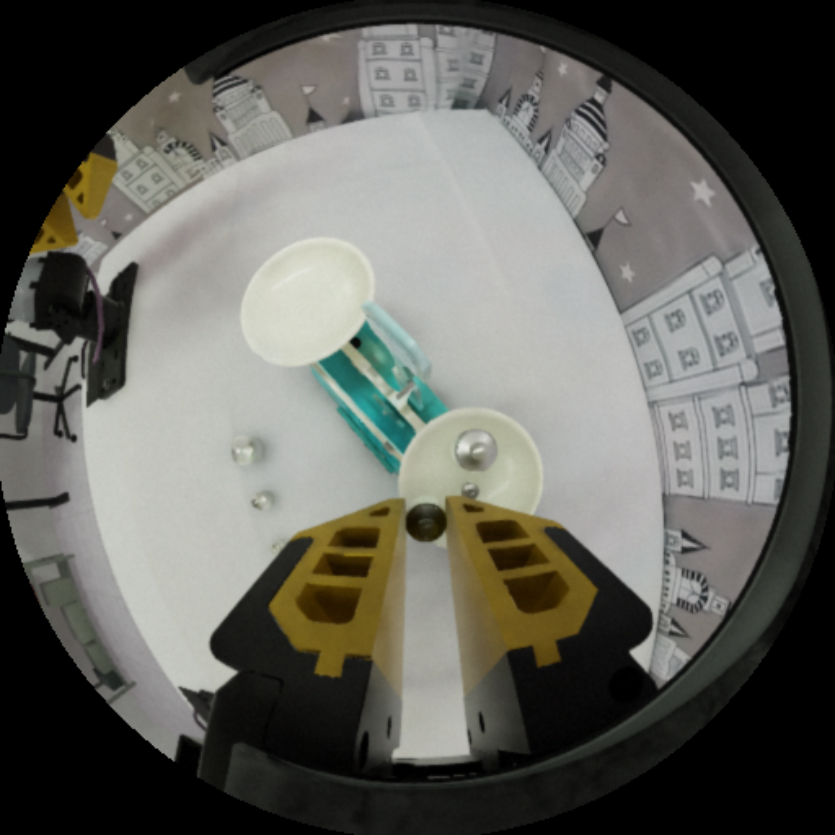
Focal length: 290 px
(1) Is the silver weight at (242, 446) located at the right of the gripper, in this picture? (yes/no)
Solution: No
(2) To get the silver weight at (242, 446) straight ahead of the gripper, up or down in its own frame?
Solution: Down
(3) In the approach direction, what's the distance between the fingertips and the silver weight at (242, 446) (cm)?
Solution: About 9.7cm
